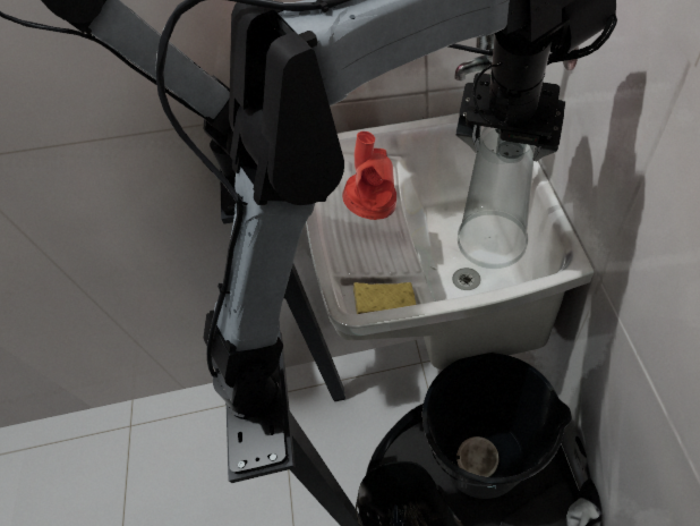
<question>Compute the depth of the black bucket seen at x=527, y=413 in camera coordinates.</question>
<answer>about 967 mm</answer>
<question>Please estimate how far the surface at x=390, y=2 lies from the black bucket seen at x=527, y=413.</question>
<answer>about 825 mm</answer>
<question>closest to cam between the surface at x=390, y=2 and the surface at x=252, y=409?</question>
<answer>the surface at x=390, y=2</answer>
<question>Compute the depth of the surface at x=483, y=39 in camera coordinates.</question>
<answer>about 696 mm</answer>
<question>how far is the surface at x=335, y=511 from the surface at x=483, y=39 in real life</question>
<answer>about 1006 mm</answer>
<question>How far does the camera sit from the surface at x=335, y=511?</question>
<answer>about 1132 mm</answer>
